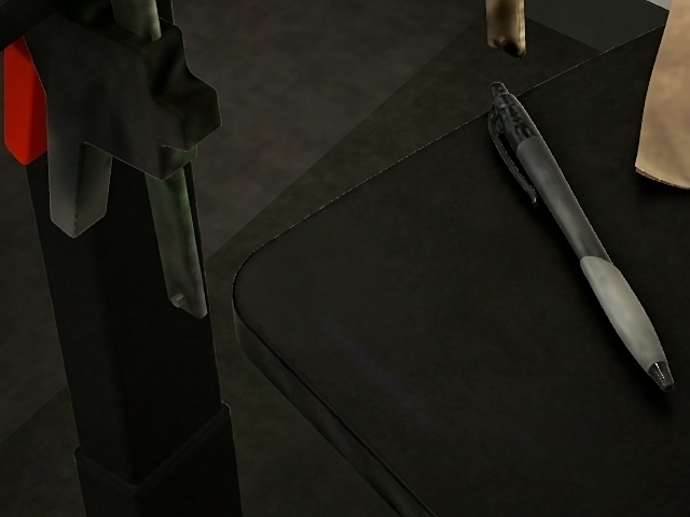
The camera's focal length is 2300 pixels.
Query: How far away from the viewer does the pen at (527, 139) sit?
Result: 0.756 metres
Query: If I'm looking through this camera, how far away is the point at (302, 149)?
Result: 2.188 metres
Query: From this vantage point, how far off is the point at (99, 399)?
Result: 1.214 metres
